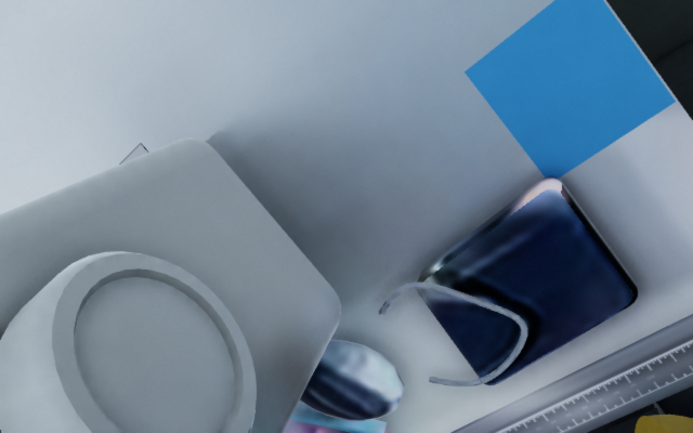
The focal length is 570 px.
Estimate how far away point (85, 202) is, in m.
0.217
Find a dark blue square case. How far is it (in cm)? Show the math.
Position in the image: (575, 284)
Edges: (486, 221), (566, 343)
Span in the image = √((566 − 486)² + (343 − 221)²) = 146 px
True span ≈ 7.9 cm
Depth = focal length × true span / span in the image = 570 × 7.9 / 146 = 30.8 cm
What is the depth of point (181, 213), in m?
0.257
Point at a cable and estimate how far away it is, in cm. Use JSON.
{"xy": [521, 323], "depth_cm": 30.5}
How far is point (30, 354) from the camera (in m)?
0.144
